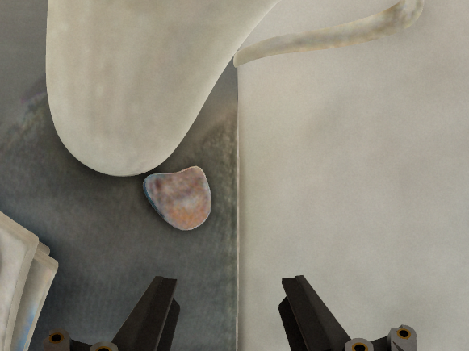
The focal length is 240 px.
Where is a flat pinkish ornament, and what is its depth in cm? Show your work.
Location: (189, 200)
Edge pixels: (173, 172), (184, 229)
Size in the image = √((184 − 173)² + (229 − 172)²) = 58 px
Actual size ≈ 5.1 cm
Depth = focal length × actual size ÷ size in the image = 240 × 5.1 ÷ 58 = 21.1 cm
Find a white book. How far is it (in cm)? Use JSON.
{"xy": [11, 282], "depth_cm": 7.8}
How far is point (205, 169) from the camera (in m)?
0.23
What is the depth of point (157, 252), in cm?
19.6
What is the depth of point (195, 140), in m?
0.23
